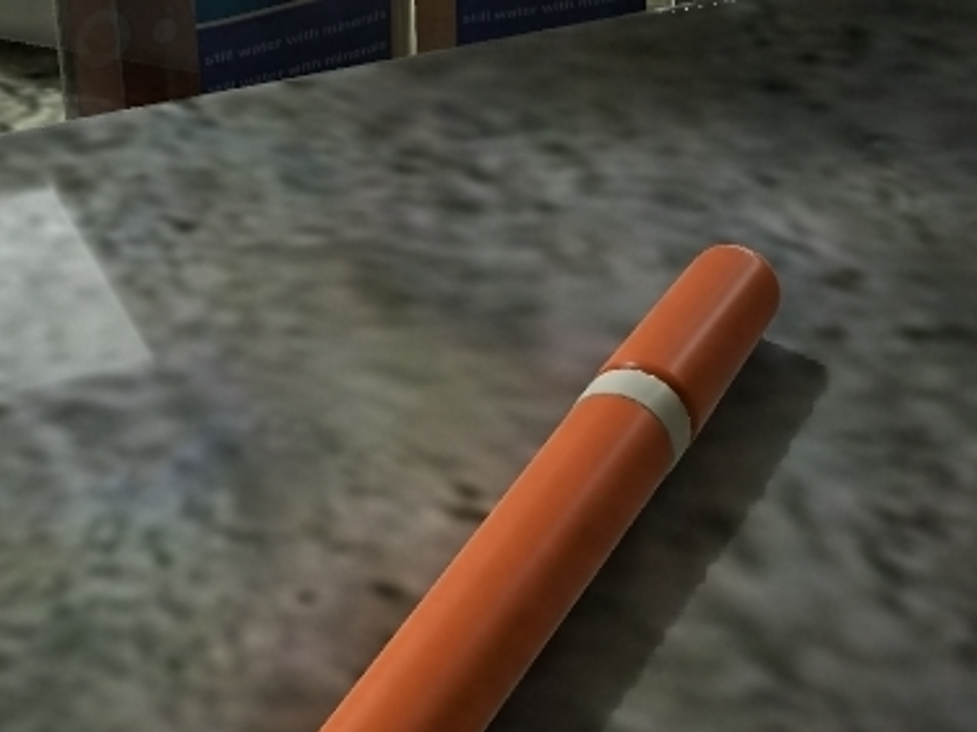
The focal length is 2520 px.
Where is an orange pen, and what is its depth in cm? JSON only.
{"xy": [561, 550], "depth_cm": 31.0}
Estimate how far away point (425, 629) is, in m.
0.296
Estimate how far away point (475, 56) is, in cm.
44.6
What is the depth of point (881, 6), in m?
0.455
